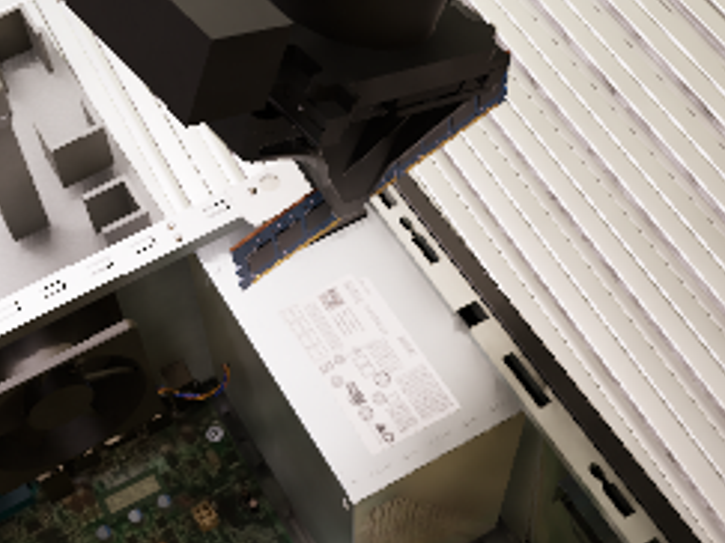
> Could you check which is nearer to the camera, point (586, 105) or point (484, 88)? Use a full sentence.
In this photo, of point (586, 105) and point (484, 88), the one closer to the camera is point (484, 88).
> Which has the larger distance to the camera, point (243, 249) or point (16, 165)? Use a full sentence.
Of the pair point (243, 249) and point (16, 165), the one farther out is point (16, 165).
> What's the distance to the ram stick located at (308, 222) from the camera position? Tell me briefly.
The depth of the ram stick located at (308, 222) is 44.9cm.
> How far from the camera would you say point (317, 452) is? Tell me briefly.
Point (317, 452) is at a depth of 50.6cm.
